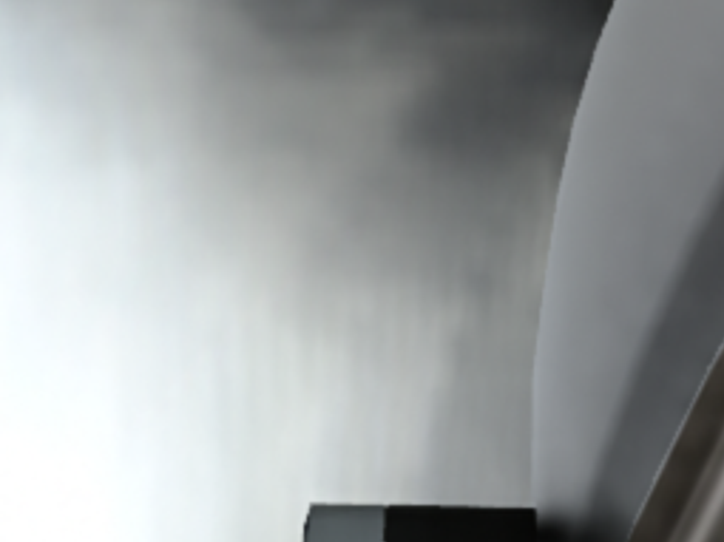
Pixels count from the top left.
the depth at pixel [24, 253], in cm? Around 15.3cm.
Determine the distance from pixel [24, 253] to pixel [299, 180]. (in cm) Around 2.5cm, point to point.
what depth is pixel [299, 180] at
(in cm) I'd estimate 16.4cm.
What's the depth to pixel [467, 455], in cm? Roughly 20.5cm from the viewpoint.
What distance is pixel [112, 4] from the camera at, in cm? Maybe 14.2cm.
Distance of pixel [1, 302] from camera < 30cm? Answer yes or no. Yes
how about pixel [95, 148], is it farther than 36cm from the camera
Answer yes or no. No
